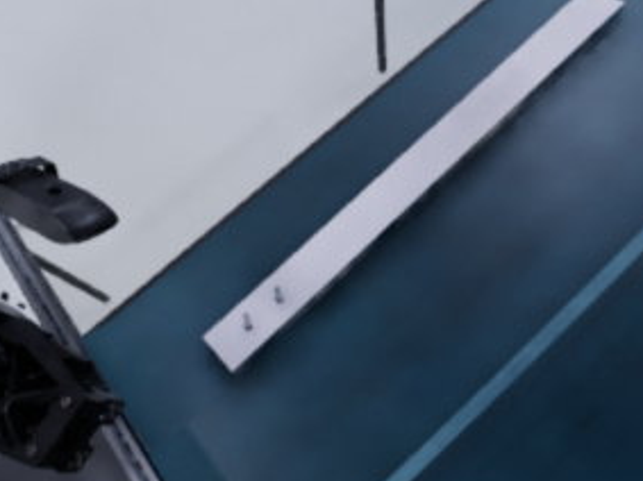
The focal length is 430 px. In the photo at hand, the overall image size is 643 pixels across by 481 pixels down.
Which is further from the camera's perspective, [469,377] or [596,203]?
[596,203]

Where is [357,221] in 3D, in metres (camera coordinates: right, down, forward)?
(0.034, -0.012, 0.406)

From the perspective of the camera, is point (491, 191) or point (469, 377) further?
point (491, 191)

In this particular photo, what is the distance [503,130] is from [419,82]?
109 mm

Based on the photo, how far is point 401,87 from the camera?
1.633ft

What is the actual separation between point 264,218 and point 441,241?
17.6cm

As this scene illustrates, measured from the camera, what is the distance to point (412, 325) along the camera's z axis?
36.4 centimetres

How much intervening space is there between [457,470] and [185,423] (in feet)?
0.745

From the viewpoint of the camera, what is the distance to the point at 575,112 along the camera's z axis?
0.442 metres

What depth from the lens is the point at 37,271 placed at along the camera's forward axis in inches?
17.81

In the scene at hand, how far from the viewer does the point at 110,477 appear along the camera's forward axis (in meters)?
0.343

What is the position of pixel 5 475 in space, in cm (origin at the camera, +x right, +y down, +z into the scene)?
(-28.5, 21.6, 35.8)

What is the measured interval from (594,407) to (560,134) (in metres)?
0.256

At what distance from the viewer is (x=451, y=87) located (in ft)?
1.592

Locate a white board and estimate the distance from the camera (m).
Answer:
(432, 171), 0.419 m

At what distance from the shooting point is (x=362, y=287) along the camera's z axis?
389 millimetres

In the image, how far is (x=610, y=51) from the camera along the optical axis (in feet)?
1.546
